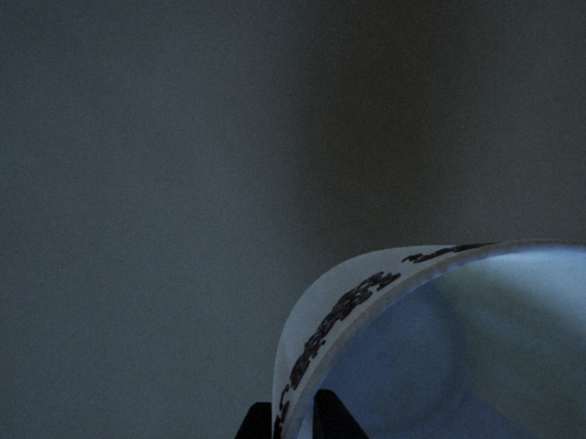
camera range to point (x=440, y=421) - 19 cm
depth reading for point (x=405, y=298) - 20 cm
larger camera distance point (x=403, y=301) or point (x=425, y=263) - Point (x=403, y=301)
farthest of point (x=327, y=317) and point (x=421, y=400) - Point (x=421, y=400)
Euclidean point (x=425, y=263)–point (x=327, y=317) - 2 cm
